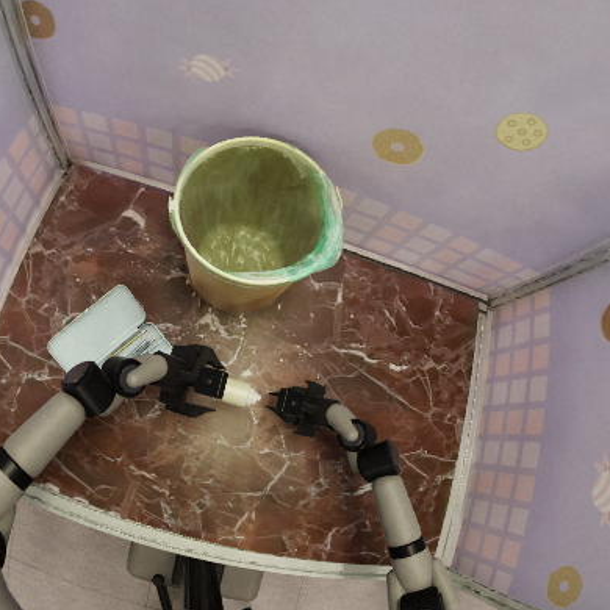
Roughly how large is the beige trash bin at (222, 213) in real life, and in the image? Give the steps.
True size ≈ 26.2 cm
Opposite edges: (229, 139), (285, 289)
Size in pixels = √((285 - 229)² + (289 - 139)²) = 160 px
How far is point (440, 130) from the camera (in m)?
0.555
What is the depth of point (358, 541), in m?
0.731
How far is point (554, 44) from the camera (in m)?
0.352
